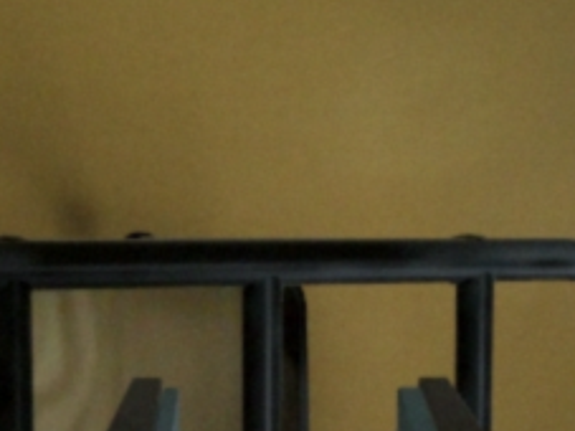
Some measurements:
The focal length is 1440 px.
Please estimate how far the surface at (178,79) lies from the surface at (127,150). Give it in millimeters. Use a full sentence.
The real-world distance between the surface at (178,79) and the surface at (127,150) is approximately 28 mm.
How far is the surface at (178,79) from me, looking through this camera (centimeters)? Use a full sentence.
The distance between the lens and the surface at (178,79) is 44.8 cm.
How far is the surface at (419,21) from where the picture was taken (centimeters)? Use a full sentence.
Seen from the camera, the surface at (419,21) lies at a depth of 49.4 cm.
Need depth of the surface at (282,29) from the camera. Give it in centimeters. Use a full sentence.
The surface at (282,29) has a depth from the camera of 46.7 cm.
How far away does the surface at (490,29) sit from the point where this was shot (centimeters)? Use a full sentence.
In this image, the depth of the surface at (490,29) is roughly 50.8 cm.
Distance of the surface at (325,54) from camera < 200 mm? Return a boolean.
False
